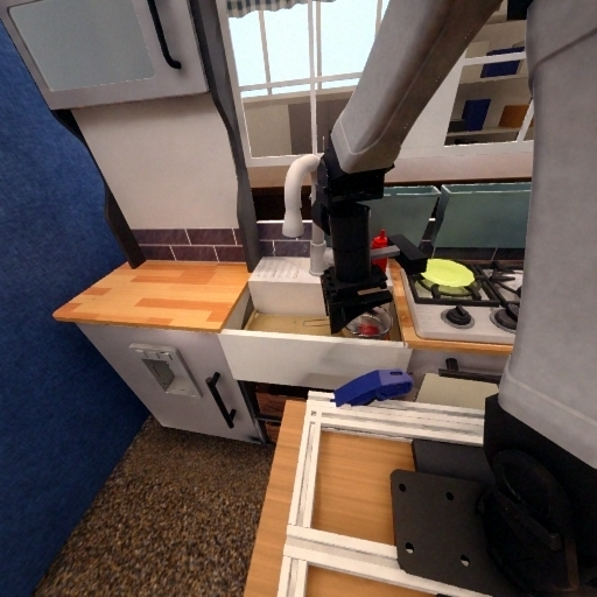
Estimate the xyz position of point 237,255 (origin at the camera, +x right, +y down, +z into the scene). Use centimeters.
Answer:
(-15.8, -11.0, 63.5)

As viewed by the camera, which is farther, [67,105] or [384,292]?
[67,105]

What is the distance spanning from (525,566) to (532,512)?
0.068 meters

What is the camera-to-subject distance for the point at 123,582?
570 mm

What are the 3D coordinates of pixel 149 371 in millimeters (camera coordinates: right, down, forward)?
(-349, 171, 578)

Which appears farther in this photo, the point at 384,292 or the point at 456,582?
the point at 384,292

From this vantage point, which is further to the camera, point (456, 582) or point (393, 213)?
point (393, 213)

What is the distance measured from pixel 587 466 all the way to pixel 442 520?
0.473ft

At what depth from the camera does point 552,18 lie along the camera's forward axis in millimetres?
91

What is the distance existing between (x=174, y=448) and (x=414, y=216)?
3.140 ft

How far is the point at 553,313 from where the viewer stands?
121 millimetres

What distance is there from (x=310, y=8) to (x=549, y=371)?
554mm

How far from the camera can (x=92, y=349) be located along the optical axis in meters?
0.652

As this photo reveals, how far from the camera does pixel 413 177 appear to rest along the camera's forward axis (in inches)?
24.92

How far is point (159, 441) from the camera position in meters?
0.818

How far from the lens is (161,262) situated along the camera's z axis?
0.683 metres

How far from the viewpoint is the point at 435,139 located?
0.447m
